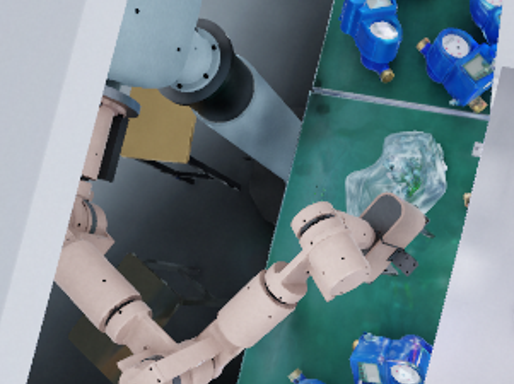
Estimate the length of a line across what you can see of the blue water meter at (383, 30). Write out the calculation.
Physical span ≈ 10.3 cm
Opposite edges: (355, 42), (401, 23)
Span in the image = √((401 − 355)² + (42 − 23)²) = 50 px
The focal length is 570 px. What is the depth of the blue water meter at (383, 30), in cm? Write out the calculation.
Depth = focal length × physical span ÷ span in the image = 570 × 10.3 ÷ 50 = 117.4 cm
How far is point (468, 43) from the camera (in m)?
1.176
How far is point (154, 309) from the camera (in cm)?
172.7
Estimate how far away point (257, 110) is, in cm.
134.6
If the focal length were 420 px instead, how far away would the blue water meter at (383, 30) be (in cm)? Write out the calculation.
Depth = focal length × physical span ÷ span in the image = 420 × 10.3 ÷ 50 = 86.5 cm
